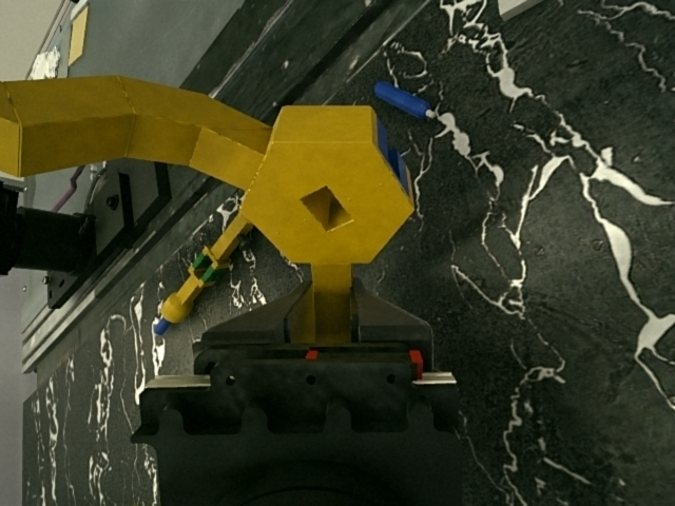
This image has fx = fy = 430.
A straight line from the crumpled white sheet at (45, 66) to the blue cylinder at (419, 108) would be 79.7cm long.
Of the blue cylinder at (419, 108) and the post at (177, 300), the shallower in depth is the blue cylinder.
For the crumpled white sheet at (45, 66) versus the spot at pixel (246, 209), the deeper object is the crumpled white sheet at (45, 66).
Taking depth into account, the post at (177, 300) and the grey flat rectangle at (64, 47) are 61.1cm apart.
